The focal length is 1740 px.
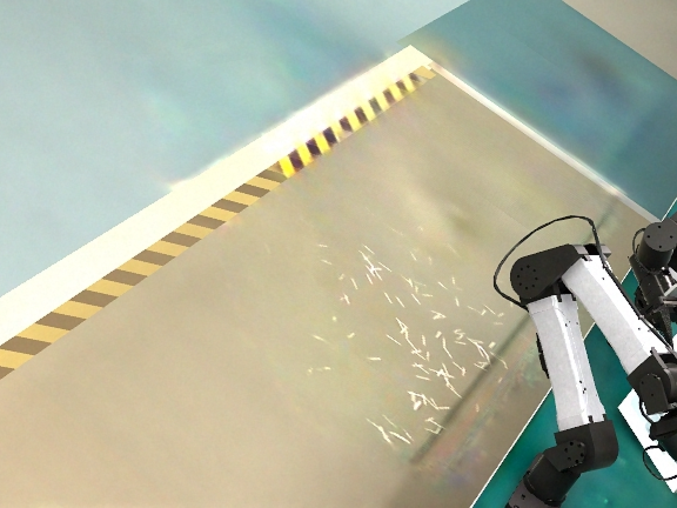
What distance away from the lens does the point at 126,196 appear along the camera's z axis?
420.6 cm

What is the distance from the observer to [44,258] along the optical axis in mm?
3803

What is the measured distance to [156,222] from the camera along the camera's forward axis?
164.56 inches

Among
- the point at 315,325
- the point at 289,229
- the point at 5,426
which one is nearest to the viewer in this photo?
the point at 5,426

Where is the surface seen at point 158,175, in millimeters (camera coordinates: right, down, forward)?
(-452, -196, 4376)

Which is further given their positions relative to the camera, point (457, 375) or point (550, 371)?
point (457, 375)

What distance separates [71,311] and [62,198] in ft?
1.457

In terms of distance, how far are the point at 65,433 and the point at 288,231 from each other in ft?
4.207

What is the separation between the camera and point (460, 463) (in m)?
3.997

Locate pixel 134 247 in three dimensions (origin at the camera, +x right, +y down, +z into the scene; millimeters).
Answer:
(-471, -15, 4034)

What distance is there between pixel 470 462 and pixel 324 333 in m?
0.469

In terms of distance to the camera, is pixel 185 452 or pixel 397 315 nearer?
pixel 185 452

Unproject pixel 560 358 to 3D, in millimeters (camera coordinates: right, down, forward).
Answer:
(325, 152, 2546)

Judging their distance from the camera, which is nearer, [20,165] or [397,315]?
[20,165]

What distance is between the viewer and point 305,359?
4.021 m

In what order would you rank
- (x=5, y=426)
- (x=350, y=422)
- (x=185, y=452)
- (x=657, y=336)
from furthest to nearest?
(x=350, y=422) → (x=185, y=452) → (x=5, y=426) → (x=657, y=336)

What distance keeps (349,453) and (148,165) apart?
3.351 feet

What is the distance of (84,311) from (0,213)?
0.327m

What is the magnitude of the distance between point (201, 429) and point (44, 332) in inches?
14.91

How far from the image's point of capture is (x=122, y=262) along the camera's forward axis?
395.3 cm

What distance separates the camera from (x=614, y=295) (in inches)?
97.98

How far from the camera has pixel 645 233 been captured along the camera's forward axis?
2.873m

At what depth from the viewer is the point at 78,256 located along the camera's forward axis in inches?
152.62
